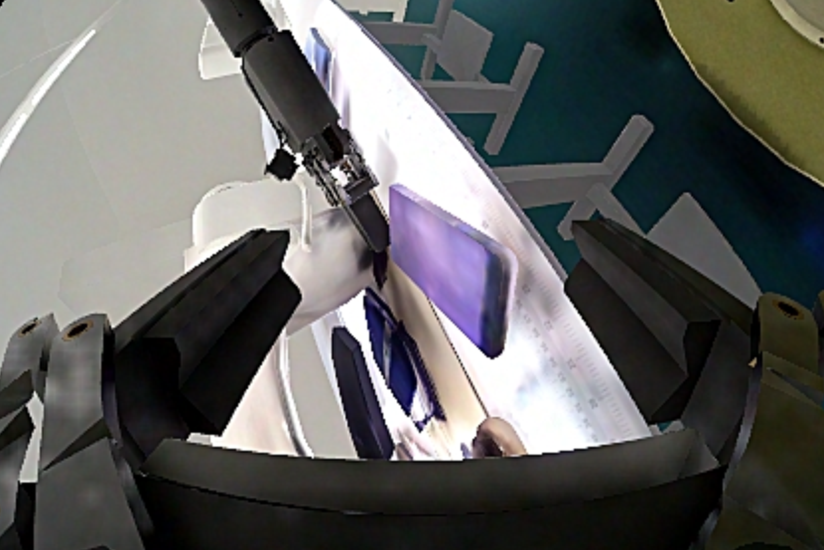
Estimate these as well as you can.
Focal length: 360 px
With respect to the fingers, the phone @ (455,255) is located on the right.
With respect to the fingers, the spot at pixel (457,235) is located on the right.
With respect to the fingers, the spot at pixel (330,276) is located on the left.
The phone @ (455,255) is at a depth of 23.4 centimetres.
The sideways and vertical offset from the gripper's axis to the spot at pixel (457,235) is 1.6 centimetres right and 3.4 centimetres down.
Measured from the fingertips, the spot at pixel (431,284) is 16.9 centimetres away.
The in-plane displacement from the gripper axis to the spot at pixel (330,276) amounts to 10.2 centimetres left and 10.8 centimetres down.
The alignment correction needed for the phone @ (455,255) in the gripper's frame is 1.5 centimetres right and 4.8 centimetres down.
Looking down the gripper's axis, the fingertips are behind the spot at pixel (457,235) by 11.4 centimetres.
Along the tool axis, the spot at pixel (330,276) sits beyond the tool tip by 22.0 centimetres.
